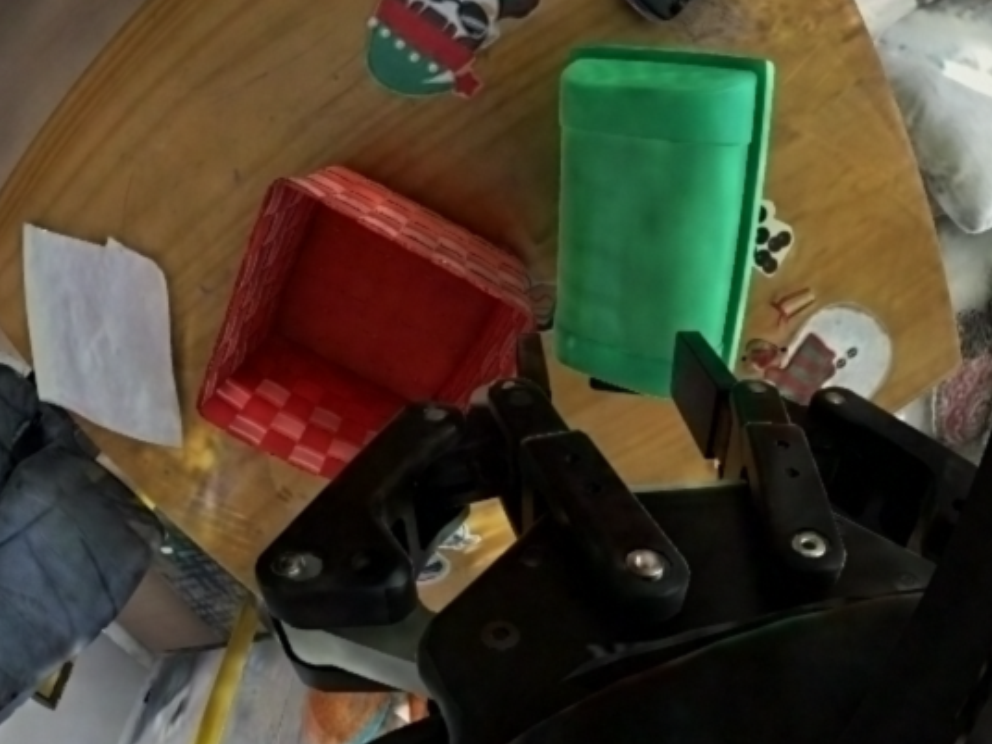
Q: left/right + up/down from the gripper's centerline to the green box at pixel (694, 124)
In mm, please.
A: right 28 and up 69
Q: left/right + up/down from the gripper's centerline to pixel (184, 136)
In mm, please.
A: left 212 and up 70
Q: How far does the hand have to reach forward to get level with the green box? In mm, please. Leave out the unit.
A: 19
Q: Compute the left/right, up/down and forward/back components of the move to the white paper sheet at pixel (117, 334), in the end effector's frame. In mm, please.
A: left 294, down 52 and forward 157
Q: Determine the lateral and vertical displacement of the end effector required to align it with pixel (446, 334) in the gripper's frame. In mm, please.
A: left 64 and down 54
